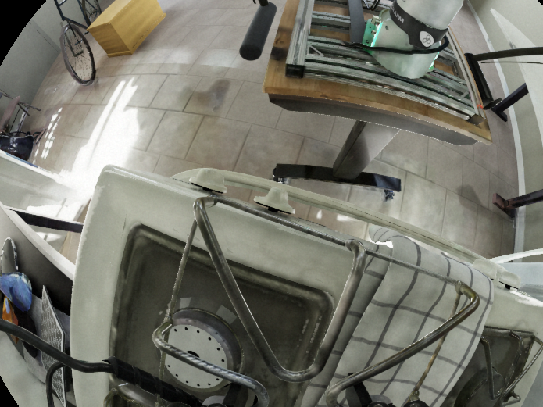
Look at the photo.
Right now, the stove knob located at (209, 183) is 22.0 centimeters from the gripper tips.
